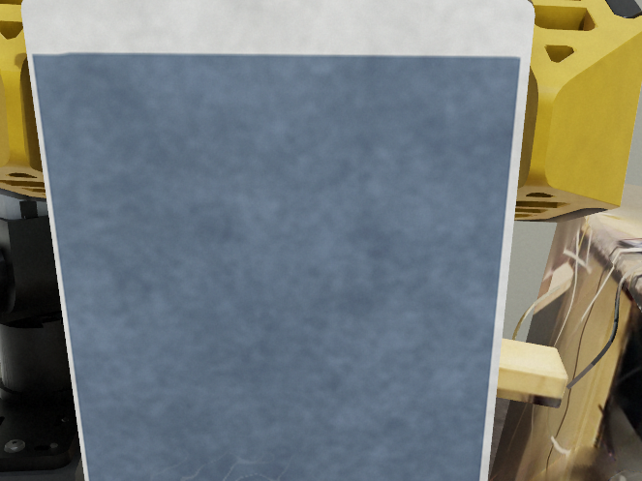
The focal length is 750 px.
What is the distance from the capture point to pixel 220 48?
0.340ft

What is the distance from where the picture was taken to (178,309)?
0.387ft

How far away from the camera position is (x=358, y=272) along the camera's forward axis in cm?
11.5

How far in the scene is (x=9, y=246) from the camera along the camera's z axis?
18.80 inches

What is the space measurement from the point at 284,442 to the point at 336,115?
0.056 meters

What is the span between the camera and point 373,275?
0.115 m

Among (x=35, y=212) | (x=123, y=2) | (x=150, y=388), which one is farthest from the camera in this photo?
(x=35, y=212)

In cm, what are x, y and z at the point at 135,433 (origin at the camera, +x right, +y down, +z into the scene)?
(-3.1, 3.2, 12.6)

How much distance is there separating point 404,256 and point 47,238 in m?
0.421

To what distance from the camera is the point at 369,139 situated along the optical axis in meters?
0.108

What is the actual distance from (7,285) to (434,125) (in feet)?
1.469

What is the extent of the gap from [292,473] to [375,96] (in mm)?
66

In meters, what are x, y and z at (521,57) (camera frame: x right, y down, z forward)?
(0.028, -0.025, 0.103)

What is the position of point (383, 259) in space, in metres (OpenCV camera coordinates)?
(0.010, 0.003, 0.115)

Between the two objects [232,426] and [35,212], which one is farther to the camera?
[35,212]

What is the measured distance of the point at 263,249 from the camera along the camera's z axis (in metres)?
0.114

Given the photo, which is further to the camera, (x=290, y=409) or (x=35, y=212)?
(x=35, y=212)

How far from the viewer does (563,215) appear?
0.155 meters

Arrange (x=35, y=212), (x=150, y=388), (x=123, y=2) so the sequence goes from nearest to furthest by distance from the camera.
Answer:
(x=123, y=2) < (x=150, y=388) < (x=35, y=212)

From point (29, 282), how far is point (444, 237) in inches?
16.86

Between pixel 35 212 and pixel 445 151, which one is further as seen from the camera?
pixel 35 212

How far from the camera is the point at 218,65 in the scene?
10.4 cm

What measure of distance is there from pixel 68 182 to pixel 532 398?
0.673 m
